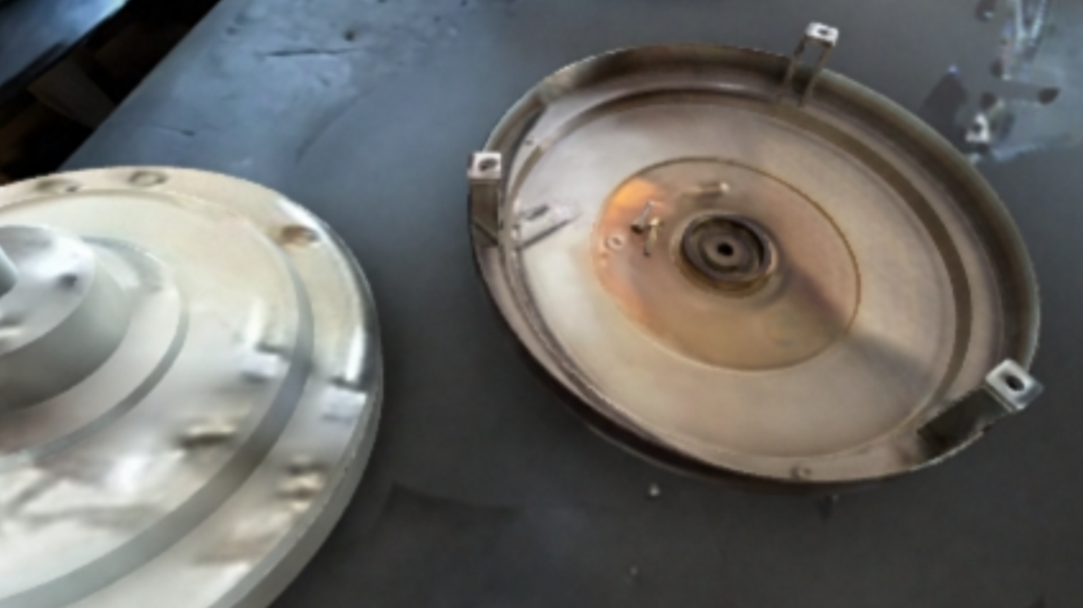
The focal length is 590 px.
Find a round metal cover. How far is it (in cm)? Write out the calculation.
Location: (851, 369)
Opposite edges: (485, 302), (1021, 234)
Size in pixels = √((1021 - 485)² + (302 - 234)²) = 540 px
Real size ≈ 20.7 cm
Depth = focal length · real size / size in pixels = 590 · 20.7 / 540 = 22.6 cm
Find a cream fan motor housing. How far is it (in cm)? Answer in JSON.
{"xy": [16, 371], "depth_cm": 14.2}
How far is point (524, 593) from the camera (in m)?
0.204
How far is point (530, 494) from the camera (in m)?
0.218
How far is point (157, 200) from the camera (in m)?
0.208
